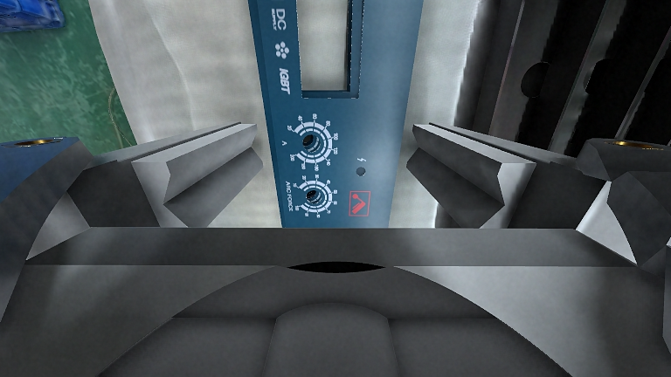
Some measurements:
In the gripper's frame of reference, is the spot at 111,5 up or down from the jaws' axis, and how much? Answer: 64 mm up.
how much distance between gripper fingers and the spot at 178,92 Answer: About 84 mm.
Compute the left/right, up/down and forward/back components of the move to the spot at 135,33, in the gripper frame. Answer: 100 mm left / 50 mm up / 18 mm forward.
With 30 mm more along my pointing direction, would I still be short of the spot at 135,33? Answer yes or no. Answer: No.
